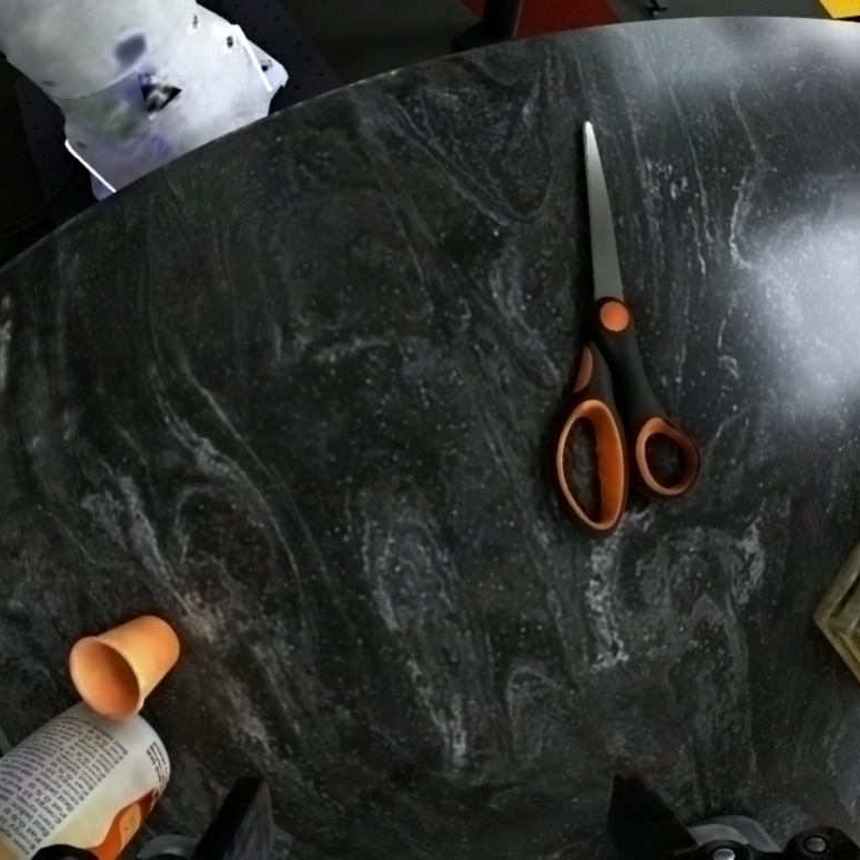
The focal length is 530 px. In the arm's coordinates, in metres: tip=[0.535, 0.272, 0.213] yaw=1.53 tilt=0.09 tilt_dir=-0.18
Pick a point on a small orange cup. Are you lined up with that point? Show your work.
Small orange cup: at (108, 657)
Where the gripper would land: (434, 633)
Gap right in the image ≈ -0.163 m
Gap up in the image ≈ -0.018 m
Image right, in the arm's axes = (cos(yaw), sin(yaw)) = (cos(1.53), sin(1.53)) = (0.041, 0.999)
Image up, in the arm's axes = (-sin(yaw), cos(yaw)) = (-0.999, 0.041)
Move = gap right × image right + gap up × image up = -0.163 × (0.041, 0.999) + (-0.018) × (-0.999, 0.041) = (0.011, -0.164) m
New position = tip + move = (0.535, 0.272) + (0.011, -0.164) = (0.546, 0.108) m
Distance to move = √(0.011² + (-0.164)²) = 0.164 m
Lined up (within 0.02 m)? 0.164 ≥ 0.02, so no
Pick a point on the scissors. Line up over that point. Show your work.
Scissors: at (609, 342)
Where the gripper would land: (434, 633)
Gap right in the image ≈ 0.081 m
Gap up in the image ≈ 0.137 m
Image right, in the arm's axes = (cos(yaw), sin(yaw)) = (cos(1.53), sin(1.53)) = (0.041, 0.999)
Image up, in the arm's axes = (-sin(yaw), cos(yaw)) = (-0.999, 0.041)
Move = gap right × image right + gap up × image up = 0.081 × (0.041, 0.999) + 0.137 × (-0.999, 0.041) = (-0.134, 0.087) m
New position = tip + move = (0.535, 0.272) + (-0.134, 0.087) = (0.401, 0.359) m
Distance to move = √((-0.134)² + 0.087²) = 0.160 m
Lined up before moving (within 0.02 m)? 0.160 ≥ 0.02, so no
